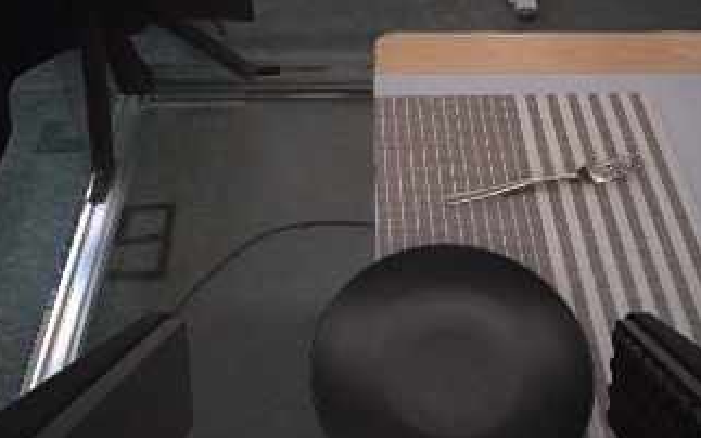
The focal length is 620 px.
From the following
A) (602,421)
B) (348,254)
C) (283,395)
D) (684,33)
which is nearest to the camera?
(602,421)

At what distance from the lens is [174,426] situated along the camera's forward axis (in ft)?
0.337

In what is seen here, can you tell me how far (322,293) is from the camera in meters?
1.223

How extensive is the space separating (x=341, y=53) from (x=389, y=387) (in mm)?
1337

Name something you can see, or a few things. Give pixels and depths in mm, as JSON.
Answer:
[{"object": "black round plate", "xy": [393, 354], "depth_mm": 468}, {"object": "silver metal fork", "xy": [584, 172], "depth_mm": 575}]

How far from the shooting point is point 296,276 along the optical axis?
4.101 ft

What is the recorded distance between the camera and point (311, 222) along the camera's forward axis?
131.7 cm

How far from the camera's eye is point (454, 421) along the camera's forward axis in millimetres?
435

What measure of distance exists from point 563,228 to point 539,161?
3.22 inches

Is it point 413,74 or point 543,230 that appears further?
point 413,74

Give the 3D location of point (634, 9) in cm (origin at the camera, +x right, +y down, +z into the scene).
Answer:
(81.8, -60.3, 173.6)

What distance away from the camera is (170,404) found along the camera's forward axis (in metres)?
0.101

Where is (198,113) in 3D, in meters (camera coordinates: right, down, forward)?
(-0.365, -0.254, 1.545)

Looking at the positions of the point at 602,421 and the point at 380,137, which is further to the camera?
the point at 380,137

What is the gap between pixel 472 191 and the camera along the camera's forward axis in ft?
1.867

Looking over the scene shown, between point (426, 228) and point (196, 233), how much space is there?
869 mm

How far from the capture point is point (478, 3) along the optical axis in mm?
1778

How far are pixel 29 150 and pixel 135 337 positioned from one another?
157.0 cm
